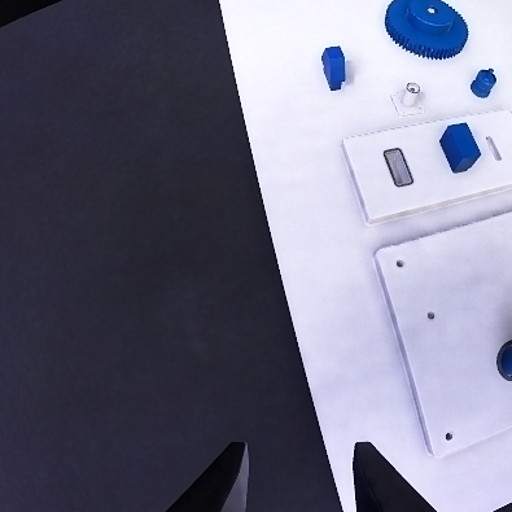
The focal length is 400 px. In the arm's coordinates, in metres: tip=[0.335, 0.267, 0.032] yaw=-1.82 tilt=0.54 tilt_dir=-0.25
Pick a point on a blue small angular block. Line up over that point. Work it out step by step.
Blue small angular block: at (337, 61)
Going straight down, the gripper lands at: (299, 412)
Error right in the picture ≈ 0.022 m
Error up in the picture ≈ 0.188 m
Picture right, in the arm's axes = (cos(yaw), sin(yaw)) = (cos(-1.82), sin(-1.82)) = (-0.247, -0.969)
Picture up, in the arm's axes = (-sin(yaw), cos(yaw)) = (0.969, -0.247)
Move = error right * picture right + error up * picture up = 0.022 * (-0.247, -0.969) + 0.188 * (0.969, -0.247) = (0.177, -0.068) m
Target = tip + move = (0.335, 0.267) + (0.177, -0.068) = (0.512, 0.199) m
Distance to move = sqrt(0.177^2 + (-0.068)^2) = 0.190 m
Lined up already (within 0.02 m)? 0.190 >= 0.02, so no
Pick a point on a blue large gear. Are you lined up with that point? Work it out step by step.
Blue large gear: at (429, 33)
Going straight down, the gripper lands at: (299, 412)
Error right in the picture ≈ 0.090 m
Error up in the picture ≈ 0.231 m
Picture right, in the arm's axes = (cos(yaw), sin(yaw)) = (cos(-1.82), sin(-1.82)) = (-0.247, -0.969)
Picture up, in the arm's axes = (-sin(yaw), cos(yaw)) = (0.969, -0.247)
Move = error right * picture right + error up * picture up = 0.090 * (-0.247, -0.969) + 0.231 * (0.969, -0.247) = (0.202, -0.144) m
Target = tip + move = (0.335, 0.267) + (0.202, -0.144) = (0.537, 0.123) m
Distance to move = sqrt(0.202^2 + (-0.144)^2) = 0.248 m
Lined up (within 0.02 m)? 0.248 >= 0.02, so no
